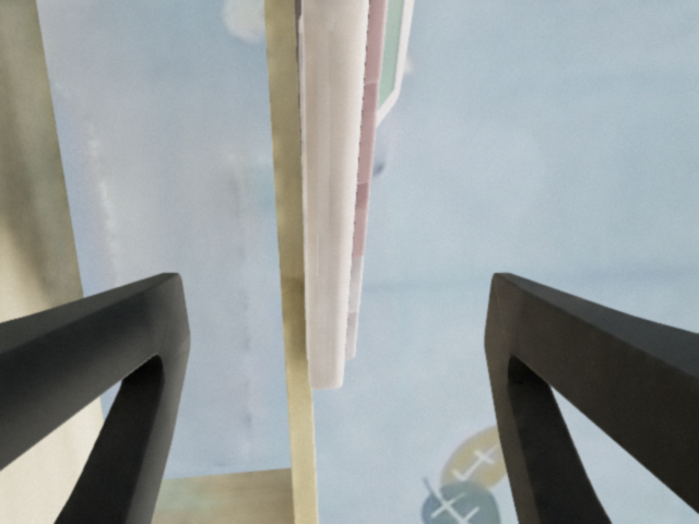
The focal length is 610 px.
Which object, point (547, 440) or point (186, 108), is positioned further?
point (186, 108)

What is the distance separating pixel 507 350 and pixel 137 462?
0.174 ft

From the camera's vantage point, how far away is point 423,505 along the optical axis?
0.341m

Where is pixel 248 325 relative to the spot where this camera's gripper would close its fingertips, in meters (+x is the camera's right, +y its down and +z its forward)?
(-0.047, 0.024, 0.197)

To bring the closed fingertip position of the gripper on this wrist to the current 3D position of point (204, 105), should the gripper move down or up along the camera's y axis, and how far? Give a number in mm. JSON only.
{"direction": "up", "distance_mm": 77}

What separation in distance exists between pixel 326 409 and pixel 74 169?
0.170 metres

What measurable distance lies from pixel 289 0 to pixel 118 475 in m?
0.116

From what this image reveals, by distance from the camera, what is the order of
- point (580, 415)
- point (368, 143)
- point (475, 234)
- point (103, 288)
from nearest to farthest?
point (368, 143)
point (103, 288)
point (475, 234)
point (580, 415)

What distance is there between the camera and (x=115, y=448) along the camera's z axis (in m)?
0.081

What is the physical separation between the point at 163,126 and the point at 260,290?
0.286 ft

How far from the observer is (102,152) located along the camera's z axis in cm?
26.7

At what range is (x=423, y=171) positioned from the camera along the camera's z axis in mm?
289

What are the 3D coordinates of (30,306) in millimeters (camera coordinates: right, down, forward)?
(-69, 10, 131)

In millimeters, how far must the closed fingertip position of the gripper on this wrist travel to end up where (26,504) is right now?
80

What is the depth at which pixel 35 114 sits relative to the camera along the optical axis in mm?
139

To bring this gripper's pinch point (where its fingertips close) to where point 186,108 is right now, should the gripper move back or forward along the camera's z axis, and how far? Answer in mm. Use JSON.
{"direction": "forward", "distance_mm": 167}

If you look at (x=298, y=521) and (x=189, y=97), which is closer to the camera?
(x=298, y=521)

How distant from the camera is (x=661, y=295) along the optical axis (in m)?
0.322

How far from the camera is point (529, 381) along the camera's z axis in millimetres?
87

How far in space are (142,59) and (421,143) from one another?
0.129 metres

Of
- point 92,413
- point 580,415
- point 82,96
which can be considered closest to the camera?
point 92,413

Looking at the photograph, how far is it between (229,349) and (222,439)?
56 millimetres

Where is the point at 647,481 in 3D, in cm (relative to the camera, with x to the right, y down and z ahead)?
(17.7, 13.1, 36.0)

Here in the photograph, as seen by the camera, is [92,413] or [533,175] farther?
[533,175]

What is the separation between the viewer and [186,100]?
0.267 m

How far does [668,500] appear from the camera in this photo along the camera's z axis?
368 millimetres

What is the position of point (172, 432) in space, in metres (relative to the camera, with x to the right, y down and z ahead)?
(-0.027, 0.026, 0.092)
